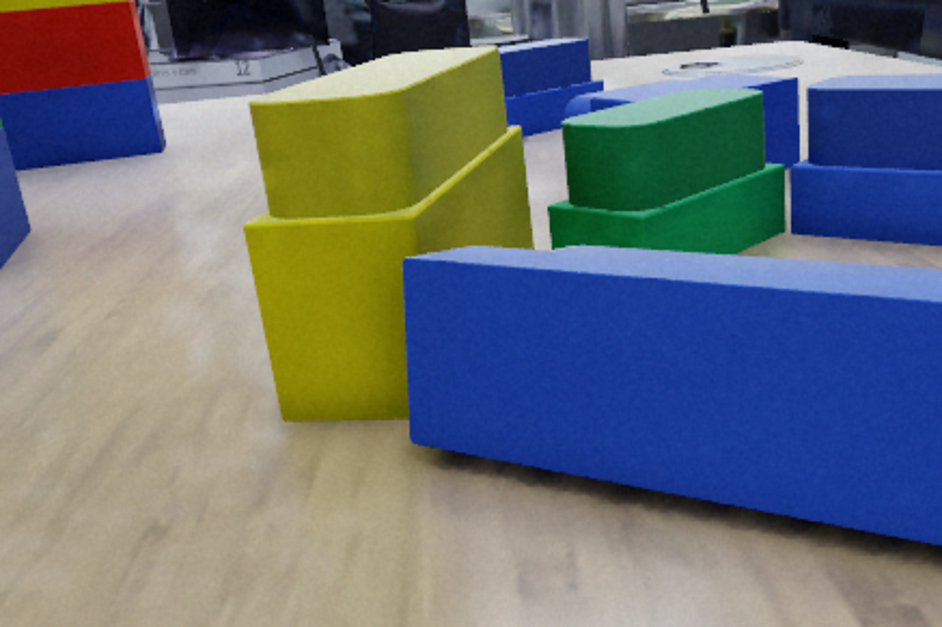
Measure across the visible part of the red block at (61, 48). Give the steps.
True size ≈ 3.9 cm
Edge pixels: (57, 6), (66, 88)
Size in the image = √((66 - 57)² + (88 - 6)²) = 82 px
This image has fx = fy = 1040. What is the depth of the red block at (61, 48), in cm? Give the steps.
Depth = focal length · true size / size in the image = 1040 · 3.9 / 82 = 49.5 cm
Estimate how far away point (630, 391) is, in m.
0.151
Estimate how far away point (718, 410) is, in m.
0.144
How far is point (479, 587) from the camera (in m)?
0.138
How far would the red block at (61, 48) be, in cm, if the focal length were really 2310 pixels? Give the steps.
Depth = focal length · true size / size in the image = 2310 · 3.9 / 82 = 109.9 cm
